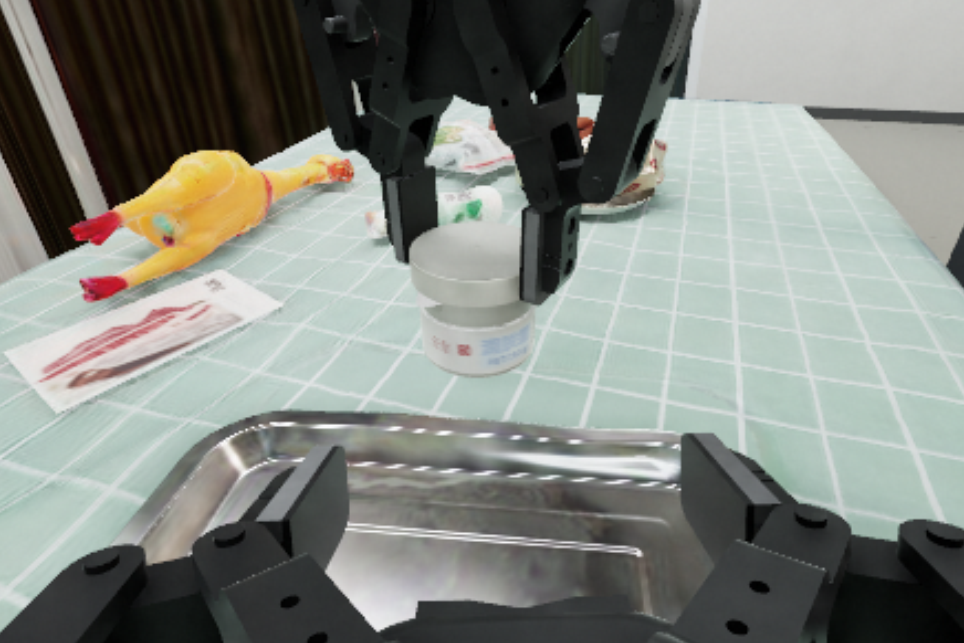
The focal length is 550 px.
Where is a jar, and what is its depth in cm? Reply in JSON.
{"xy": [445, 345], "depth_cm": 21.6}
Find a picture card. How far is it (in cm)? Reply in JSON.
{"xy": [215, 297], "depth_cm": 40.3}
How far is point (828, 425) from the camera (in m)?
0.285
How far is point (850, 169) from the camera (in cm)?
64.7
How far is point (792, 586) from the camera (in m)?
0.072
